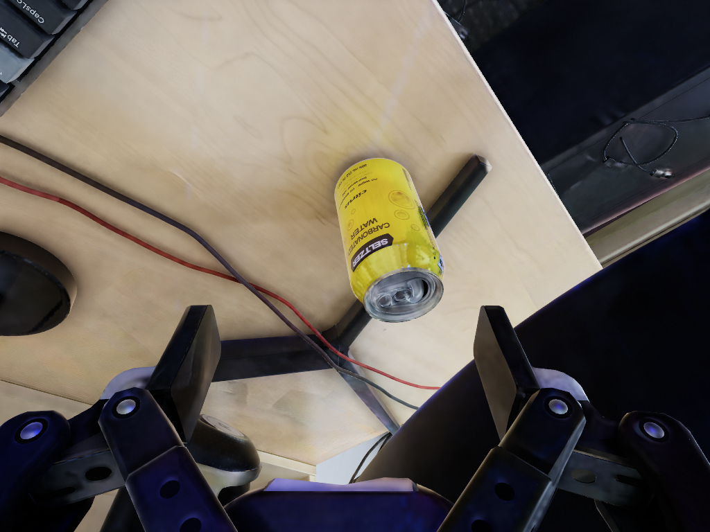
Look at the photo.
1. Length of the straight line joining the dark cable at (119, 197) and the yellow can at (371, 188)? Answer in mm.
The direct distance between the dark cable at (119, 197) and the yellow can at (371, 188) works out to 196mm.
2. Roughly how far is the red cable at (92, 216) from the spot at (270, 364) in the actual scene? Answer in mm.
The distance from the red cable at (92, 216) to the spot at (270, 364) is 243mm.
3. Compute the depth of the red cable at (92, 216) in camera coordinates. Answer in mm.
Relative to the camera, the red cable at (92, 216) sits at a depth of 353mm.
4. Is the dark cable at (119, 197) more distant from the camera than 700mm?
no
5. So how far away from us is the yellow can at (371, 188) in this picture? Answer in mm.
The yellow can at (371, 188) lies at roughly 319mm from the camera.
